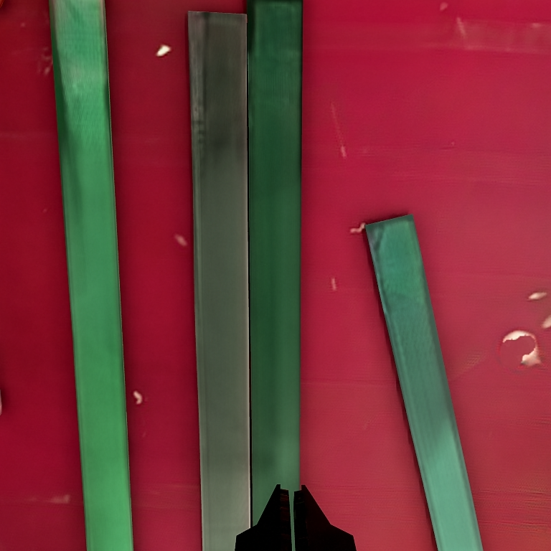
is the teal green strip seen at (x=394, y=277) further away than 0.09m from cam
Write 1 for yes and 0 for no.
1

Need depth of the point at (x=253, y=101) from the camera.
0.155m

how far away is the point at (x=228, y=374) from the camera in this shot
0.169m

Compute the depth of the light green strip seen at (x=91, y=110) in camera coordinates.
0.155m

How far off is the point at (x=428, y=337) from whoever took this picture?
0.168m

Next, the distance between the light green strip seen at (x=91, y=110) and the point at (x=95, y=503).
0.133m

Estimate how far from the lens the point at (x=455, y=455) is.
0.174m

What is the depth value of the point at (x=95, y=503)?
0.176m

